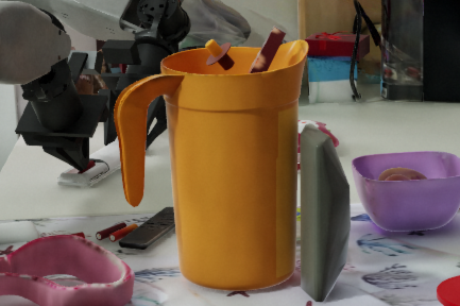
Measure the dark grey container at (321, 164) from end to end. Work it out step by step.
True size ≈ 16.2 cm
Edges: (324, 132), (326, 298)
Size in pixels = √((326 − 324)² + (298 − 132)²) = 166 px
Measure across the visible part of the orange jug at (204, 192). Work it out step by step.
True size ≈ 24.7 cm
Edges: (199, 285), (213, 40)
Size in pixels = √((213 − 199)² + (285 − 40)²) = 245 px
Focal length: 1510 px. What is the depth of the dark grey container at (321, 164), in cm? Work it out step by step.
Depth = focal length × true size / size in pixels = 1510 × 16.2 / 166 = 147.4 cm
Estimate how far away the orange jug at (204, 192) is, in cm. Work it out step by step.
Depth = focal length × true size / size in pixels = 1510 × 24.7 / 245 = 152.2 cm
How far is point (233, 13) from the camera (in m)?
2.420
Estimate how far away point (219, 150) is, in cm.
146.8
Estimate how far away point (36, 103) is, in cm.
180.7
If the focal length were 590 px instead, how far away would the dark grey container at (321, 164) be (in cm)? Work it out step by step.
Depth = focal length × true size / size in pixels = 590 × 16.2 / 166 = 57.6 cm
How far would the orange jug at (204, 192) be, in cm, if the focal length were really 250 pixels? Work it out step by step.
Depth = focal length × true size / size in pixels = 250 × 24.7 / 245 = 25.2 cm
